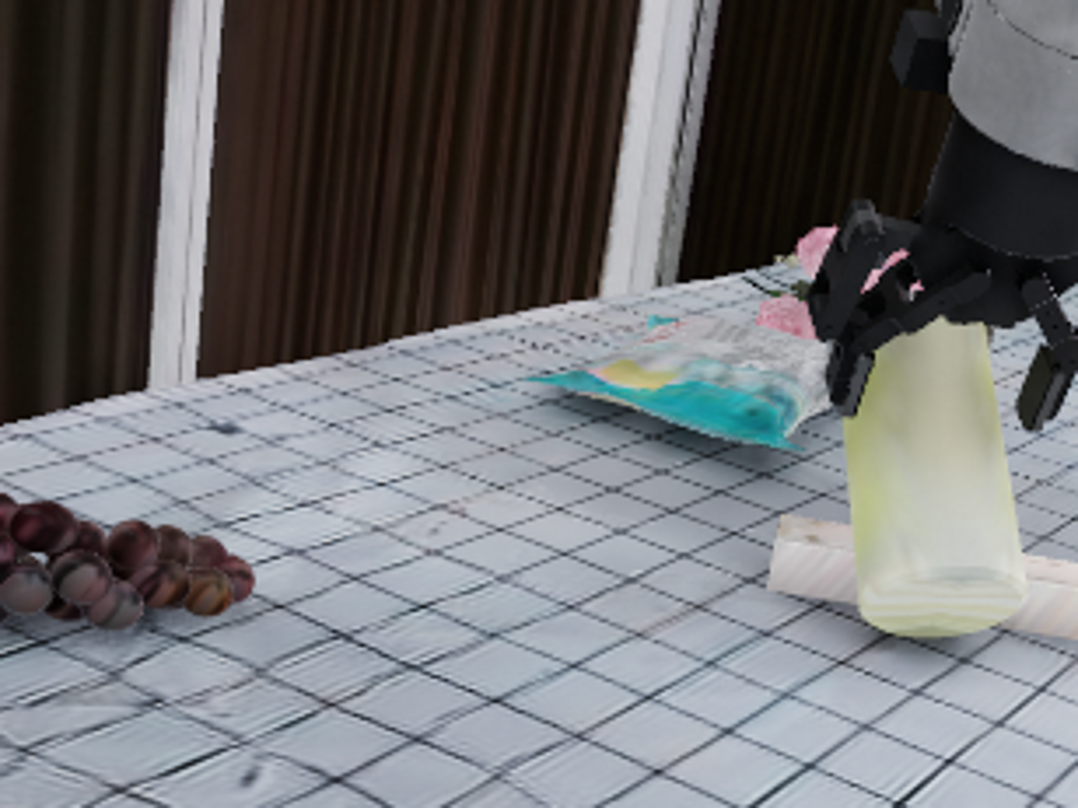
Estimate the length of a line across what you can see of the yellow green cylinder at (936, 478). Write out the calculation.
Physical size: about 7.1 cm
Opposite edges: (851, 492), (1007, 467)
Size in the image = sqrt((1007 - 851)^2 + (492 - 467)^2) = 158 px
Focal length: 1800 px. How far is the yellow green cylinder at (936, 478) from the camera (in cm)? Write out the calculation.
Distance = focal length * physical size / size in the image = 1800 * 7.1 / 158 = 80.9 cm
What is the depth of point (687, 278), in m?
2.071
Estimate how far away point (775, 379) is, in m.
1.069
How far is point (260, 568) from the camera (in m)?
0.790
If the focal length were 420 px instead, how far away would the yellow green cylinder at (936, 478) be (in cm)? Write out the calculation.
Distance = focal length * physical size / size in the image = 420 * 7.1 / 158 = 18.9 cm
